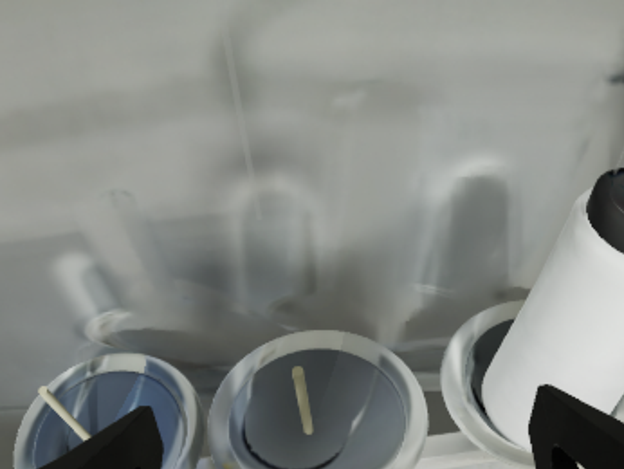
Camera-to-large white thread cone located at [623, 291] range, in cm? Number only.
16.4
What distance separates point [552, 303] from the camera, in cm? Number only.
20.0
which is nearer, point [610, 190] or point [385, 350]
point [610, 190]
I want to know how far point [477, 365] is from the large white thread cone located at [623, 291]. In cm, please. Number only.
17.3
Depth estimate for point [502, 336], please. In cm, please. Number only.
34.0
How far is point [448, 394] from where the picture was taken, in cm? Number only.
31.0
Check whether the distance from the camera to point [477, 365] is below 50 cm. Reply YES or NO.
YES.
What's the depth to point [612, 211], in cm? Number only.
16.0
